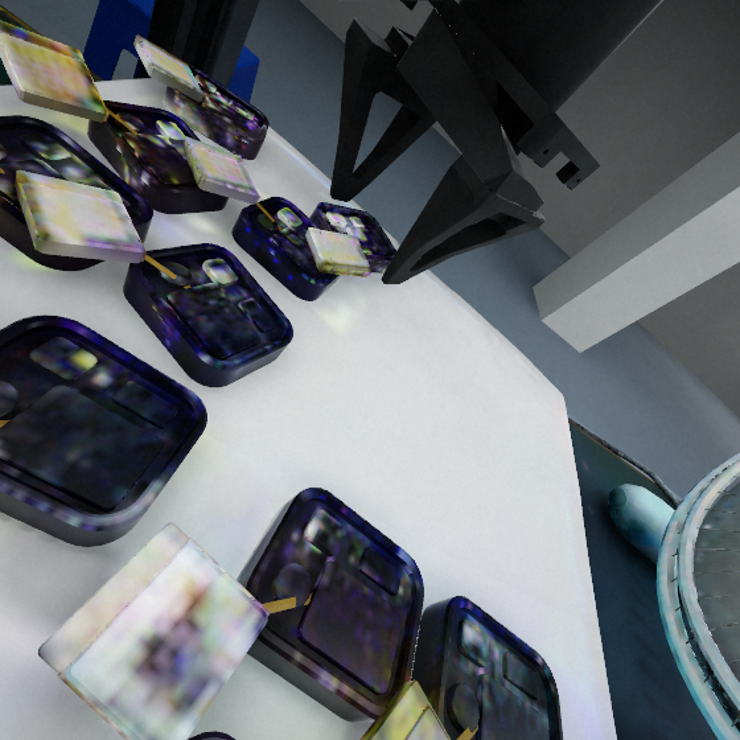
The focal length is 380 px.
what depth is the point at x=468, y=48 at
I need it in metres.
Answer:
0.126 meters.
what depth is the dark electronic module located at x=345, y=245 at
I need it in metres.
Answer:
0.182 meters.
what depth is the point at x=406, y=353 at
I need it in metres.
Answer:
0.200 meters.
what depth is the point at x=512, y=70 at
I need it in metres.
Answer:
0.120 meters.
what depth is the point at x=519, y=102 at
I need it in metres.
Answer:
0.120 meters.
